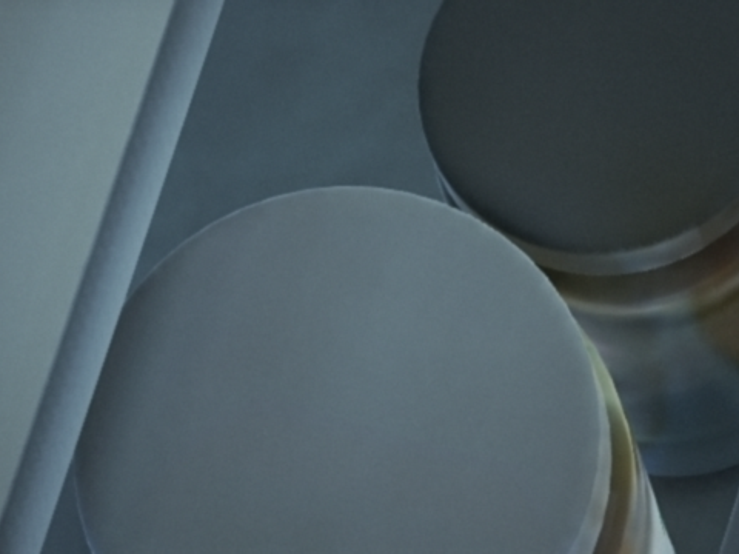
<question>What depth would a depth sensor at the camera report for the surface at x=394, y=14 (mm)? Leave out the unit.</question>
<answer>702</answer>
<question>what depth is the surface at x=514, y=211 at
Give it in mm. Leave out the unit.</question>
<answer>544</answer>
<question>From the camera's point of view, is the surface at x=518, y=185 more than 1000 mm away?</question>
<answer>no</answer>
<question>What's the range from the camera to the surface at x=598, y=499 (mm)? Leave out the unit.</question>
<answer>516</answer>
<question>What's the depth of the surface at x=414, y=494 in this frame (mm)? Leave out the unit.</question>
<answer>513</answer>
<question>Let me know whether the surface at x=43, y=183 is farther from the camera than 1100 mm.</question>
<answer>no</answer>
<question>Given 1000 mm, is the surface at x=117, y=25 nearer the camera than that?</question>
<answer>yes</answer>
